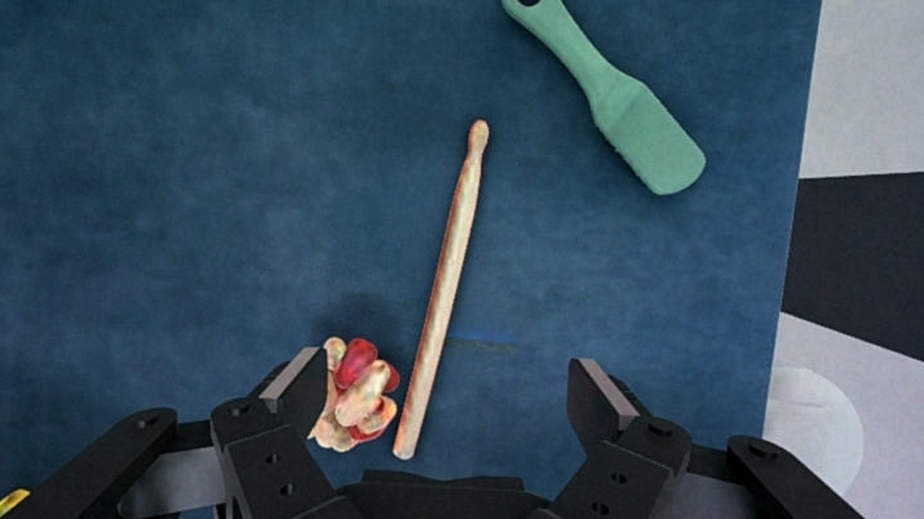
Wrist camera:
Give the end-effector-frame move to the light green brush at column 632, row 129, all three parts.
right 11.2 centimetres; up 10.2 centimetres; forward 11.8 centimetres
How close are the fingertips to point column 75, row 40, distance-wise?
35.1 centimetres
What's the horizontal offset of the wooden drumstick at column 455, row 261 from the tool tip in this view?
right 0.4 centimetres
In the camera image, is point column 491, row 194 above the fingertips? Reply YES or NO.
YES
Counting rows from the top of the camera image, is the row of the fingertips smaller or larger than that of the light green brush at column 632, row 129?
larger
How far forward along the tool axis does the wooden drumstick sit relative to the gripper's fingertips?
12.5 centimetres
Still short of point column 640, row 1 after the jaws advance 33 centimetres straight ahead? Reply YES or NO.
NO
